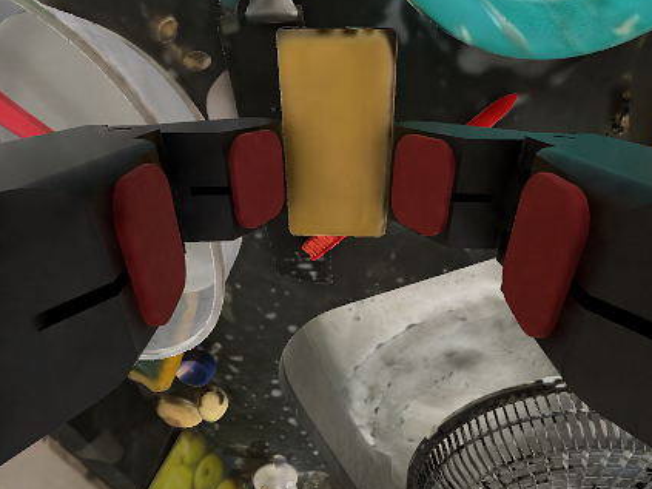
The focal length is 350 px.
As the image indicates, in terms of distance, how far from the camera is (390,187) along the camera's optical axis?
0.148 metres

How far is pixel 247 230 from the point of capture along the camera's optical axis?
137 millimetres

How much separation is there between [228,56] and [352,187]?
0.420ft

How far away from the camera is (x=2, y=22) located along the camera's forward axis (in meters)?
0.215

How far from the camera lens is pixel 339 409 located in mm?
479

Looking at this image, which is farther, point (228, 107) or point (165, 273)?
point (228, 107)

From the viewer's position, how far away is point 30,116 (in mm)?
202

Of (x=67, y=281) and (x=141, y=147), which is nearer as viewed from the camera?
(x=67, y=281)

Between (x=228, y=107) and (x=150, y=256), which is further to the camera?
(x=228, y=107)

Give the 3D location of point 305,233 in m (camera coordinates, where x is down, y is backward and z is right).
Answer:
(-0.005, -0.171, -0.009)

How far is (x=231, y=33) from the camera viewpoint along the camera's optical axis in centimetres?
21.6

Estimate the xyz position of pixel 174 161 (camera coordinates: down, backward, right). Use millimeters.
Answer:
(-27, -119, -49)

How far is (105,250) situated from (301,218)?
0.356 ft

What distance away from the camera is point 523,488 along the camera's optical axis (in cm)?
31.1

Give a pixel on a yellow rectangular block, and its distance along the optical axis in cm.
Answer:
[344, 82], 14.3 cm

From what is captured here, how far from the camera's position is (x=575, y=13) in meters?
0.184

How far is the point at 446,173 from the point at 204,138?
0.079m

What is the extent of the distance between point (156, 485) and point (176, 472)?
0.024 meters
